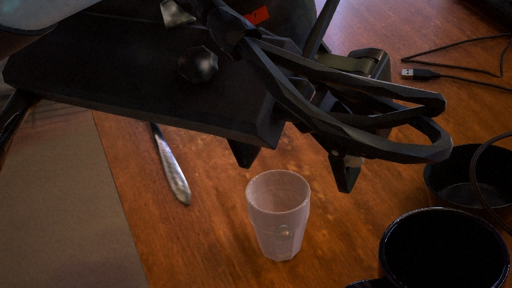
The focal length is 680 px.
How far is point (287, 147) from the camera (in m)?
0.672
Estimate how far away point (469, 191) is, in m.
0.606
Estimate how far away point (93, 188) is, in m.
1.864
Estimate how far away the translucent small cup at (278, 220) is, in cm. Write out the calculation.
Real span ≈ 7.4 cm
Endpoints: (278, 170), (278, 261)
Span in the image = 261 − 170 = 91 px
Depth = focal length × real span ÷ span in the image = 680 × 7.4 ÷ 91 = 55.3 cm
